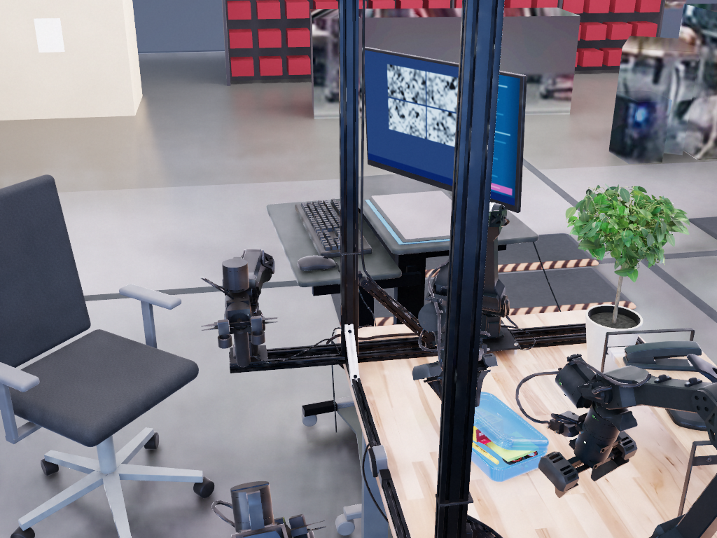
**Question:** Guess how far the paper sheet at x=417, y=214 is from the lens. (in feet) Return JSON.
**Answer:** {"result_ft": 8.4}

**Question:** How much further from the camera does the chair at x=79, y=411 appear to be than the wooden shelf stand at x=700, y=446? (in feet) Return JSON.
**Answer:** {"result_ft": 3.0}

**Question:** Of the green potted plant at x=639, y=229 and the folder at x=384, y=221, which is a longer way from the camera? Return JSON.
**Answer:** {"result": "folder"}

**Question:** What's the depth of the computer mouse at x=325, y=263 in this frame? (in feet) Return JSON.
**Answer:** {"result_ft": 7.7}

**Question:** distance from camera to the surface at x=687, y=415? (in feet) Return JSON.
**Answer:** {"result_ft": 5.0}

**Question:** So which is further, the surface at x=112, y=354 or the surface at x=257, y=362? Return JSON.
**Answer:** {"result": "surface at x=112, y=354"}

